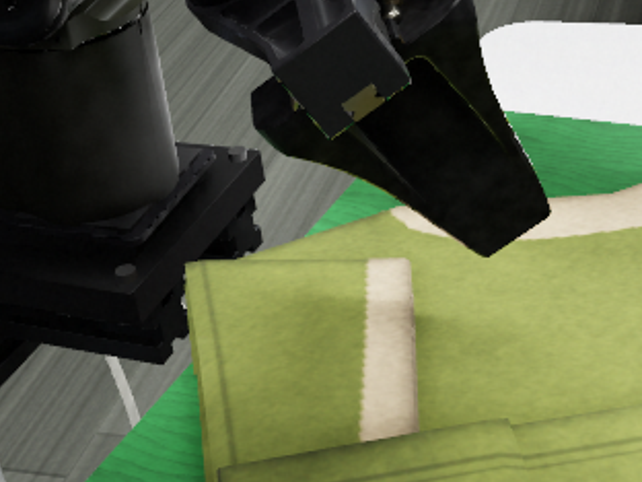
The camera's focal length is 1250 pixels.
- what is distance of the spot at pixel (326, 161) to the camera
In inches, please.
= 11.0
- Give me the range from the camera to the spot at pixel (420, 128). In inches, please.
= 11.5
- Now find how far the spot at pixel (326, 161) is from the spot at pixel (476, 79). In inches, please.
= 1.5
- Depth to the spot at pixel (476, 79), please. In inches, please.
= 10.8
- Report the depth value at the spot at pixel (235, 277). In inches, please.
= 16.7
- Tell me the distance from the camera to the spot at pixel (359, 79). In inches, please.
= 9.4
